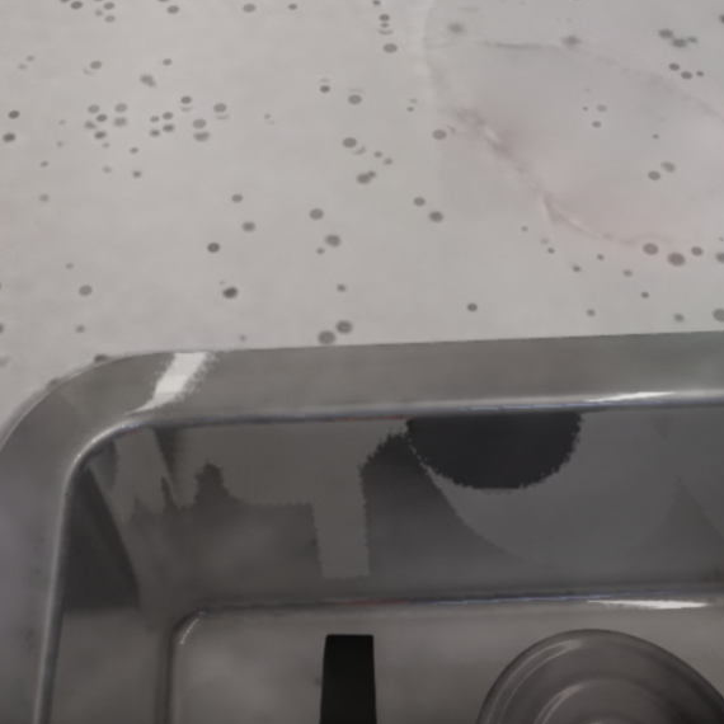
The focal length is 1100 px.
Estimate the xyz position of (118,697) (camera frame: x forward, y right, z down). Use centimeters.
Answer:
(19.9, -4.4, 6.1)

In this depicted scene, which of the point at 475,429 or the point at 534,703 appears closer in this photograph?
the point at 534,703

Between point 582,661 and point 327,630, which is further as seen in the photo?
point 327,630

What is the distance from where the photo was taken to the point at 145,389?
19.2cm

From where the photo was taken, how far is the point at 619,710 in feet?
0.564

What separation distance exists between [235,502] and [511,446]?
5.3 cm

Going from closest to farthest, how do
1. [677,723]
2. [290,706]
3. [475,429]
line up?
[677,723], [475,429], [290,706]

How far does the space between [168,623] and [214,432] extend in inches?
2.56

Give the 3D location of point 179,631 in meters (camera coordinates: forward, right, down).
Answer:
(0.239, -0.040, 0.059)

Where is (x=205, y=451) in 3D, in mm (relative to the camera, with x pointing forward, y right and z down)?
(196, -28, 16)

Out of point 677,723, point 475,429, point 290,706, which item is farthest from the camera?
point 290,706

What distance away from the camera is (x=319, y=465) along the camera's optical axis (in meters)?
0.201

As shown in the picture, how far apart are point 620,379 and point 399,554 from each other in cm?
6.3

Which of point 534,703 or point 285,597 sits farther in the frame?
point 285,597

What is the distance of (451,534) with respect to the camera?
0.222 metres

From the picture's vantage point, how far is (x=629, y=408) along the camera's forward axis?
192mm

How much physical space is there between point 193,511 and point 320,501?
0.025 metres

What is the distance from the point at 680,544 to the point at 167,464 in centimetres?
10.8

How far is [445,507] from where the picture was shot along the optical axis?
214 mm

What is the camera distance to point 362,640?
0.151 meters

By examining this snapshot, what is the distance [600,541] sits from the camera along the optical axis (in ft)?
0.747

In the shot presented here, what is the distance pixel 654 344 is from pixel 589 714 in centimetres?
6.6

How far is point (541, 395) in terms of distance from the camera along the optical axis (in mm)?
191
